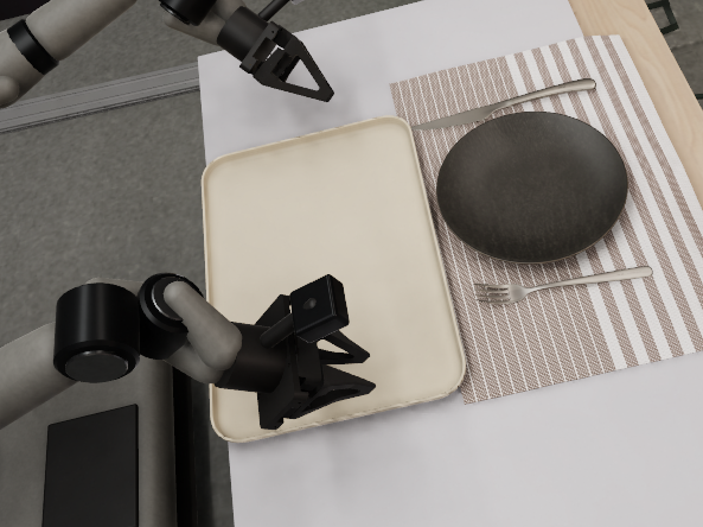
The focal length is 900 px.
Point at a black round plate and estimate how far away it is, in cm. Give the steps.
Pixel: (522, 208)
Edge pixels: (436, 188), (628, 188)
Size in pixels = 628 − 436 = 192 px
True size ≈ 21.0 cm
Depth = focal length × true size / size in pixels = 900 × 21.0 / 192 = 98.4 cm
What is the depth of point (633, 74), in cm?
110.6
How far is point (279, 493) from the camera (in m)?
0.87
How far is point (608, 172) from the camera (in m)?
0.99
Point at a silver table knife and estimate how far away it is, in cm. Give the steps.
Pixel: (577, 83)
Edge pixels: (419, 130), (594, 81)
Size in pixels = √((594 − 419)² + (130 − 81)²) = 182 px
True size ≈ 22.0 cm
Depth = focal length × true size / size in pixels = 900 × 22.0 / 182 = 108.8 cm
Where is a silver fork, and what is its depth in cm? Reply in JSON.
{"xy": [621, 274], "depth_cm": 93.3}
